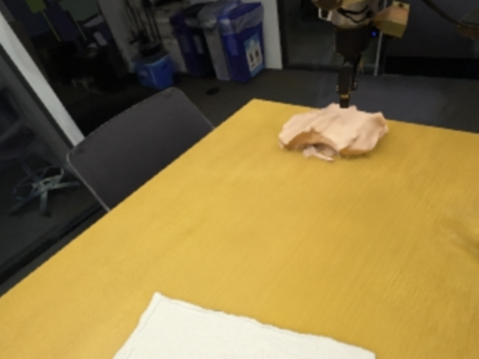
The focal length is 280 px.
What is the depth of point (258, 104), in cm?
108.6
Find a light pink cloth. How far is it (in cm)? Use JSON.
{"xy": [340, 134], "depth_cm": 73.2}
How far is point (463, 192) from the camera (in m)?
0.62
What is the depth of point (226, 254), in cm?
63.1
